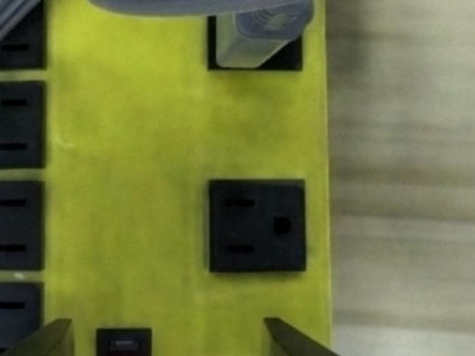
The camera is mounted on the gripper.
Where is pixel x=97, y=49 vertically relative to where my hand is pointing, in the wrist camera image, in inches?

up 2.2 inches

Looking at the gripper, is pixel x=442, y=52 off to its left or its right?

right

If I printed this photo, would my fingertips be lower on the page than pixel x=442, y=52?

yes

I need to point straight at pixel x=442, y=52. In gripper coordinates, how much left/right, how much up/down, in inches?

right 3.6 inches, then up 1.8 inches

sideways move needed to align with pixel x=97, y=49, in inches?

left 0.8 inches

